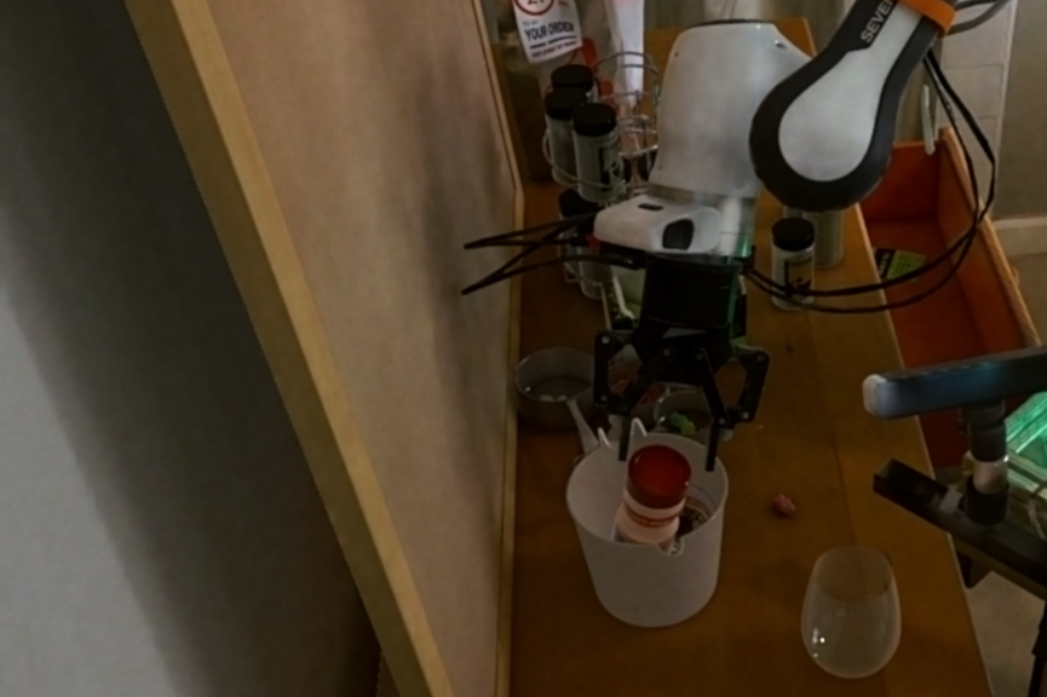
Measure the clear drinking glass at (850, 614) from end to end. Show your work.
Physical size ≈ 10.5 cm
Opposite edges: (850, 544), (850, 677)
Size in pixels = 677 − 544 = 133 px
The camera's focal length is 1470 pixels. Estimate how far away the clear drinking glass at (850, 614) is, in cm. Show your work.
Distance = focal length × physical size ÷ size in pixels = 1470 × 10.5 ÷ 133 = 116.1 cm
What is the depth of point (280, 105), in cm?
76.2
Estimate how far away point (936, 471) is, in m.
2.598
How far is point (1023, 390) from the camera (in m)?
1.094
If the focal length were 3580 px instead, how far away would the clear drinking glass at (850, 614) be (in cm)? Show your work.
Distance = focal length × physical size ÷ size in pixels = 3580 × 10.5 ÷ 133 = 282.6 cm
